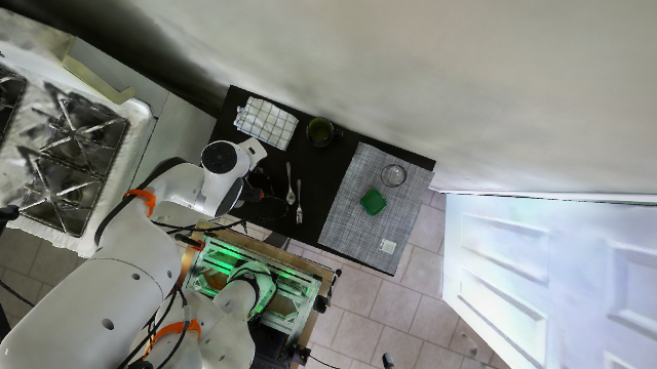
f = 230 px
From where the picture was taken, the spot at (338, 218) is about 0.930 m away.
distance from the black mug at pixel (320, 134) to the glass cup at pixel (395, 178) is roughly 0.350 m
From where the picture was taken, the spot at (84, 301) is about 0.245 m away.
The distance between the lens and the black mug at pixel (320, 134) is 0.930 m.
